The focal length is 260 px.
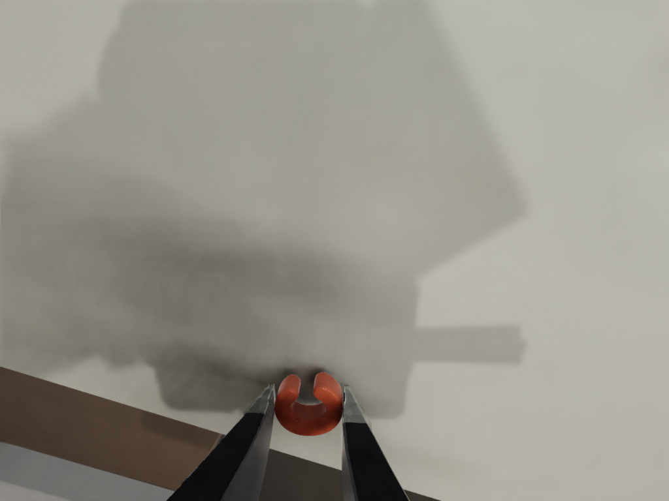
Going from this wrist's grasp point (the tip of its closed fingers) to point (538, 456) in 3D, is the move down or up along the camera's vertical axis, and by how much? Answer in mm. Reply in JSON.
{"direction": "down", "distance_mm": 33}

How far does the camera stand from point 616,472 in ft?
0.37

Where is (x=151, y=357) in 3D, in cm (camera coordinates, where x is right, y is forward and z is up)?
(-7.0, 10.1, -4.1)

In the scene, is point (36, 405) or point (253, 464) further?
point (36, 405)

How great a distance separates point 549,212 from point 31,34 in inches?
5.90

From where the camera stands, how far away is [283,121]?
0.07m

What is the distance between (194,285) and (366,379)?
7.1 cm

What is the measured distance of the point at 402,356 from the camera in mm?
97

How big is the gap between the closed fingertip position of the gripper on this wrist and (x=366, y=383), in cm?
2.1

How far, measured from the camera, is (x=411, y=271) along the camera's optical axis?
3.39 inches

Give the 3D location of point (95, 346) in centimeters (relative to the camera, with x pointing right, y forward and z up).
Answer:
(-9.0, 10.0, -3.6)

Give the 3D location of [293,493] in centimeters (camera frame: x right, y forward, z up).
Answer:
(-5.1, 33.1, -30.4)

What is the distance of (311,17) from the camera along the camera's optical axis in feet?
0.21

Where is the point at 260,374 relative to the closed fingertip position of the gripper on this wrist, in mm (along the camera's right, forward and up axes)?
(-20, 5, 6)

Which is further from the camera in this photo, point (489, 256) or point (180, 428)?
point (180, 428)

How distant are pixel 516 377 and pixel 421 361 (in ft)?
0.12

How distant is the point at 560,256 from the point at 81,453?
193.4 centimetres

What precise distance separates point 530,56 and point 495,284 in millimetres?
63

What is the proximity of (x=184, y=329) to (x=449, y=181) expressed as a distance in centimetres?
10.2

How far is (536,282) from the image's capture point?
8.6cm

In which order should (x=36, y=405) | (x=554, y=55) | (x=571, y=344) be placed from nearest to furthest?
(x=554, y=55), (x=571, y=344), (x=36, y=405)

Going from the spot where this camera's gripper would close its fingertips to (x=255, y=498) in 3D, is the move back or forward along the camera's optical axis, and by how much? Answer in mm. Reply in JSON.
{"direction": "back", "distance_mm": 23}

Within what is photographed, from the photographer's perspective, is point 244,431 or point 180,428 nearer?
point 244,431

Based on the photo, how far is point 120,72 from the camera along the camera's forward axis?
0.232 feet

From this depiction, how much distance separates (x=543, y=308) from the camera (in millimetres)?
89

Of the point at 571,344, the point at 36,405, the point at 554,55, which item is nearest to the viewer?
the point at 554,55

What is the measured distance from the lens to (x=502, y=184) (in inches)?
3.02
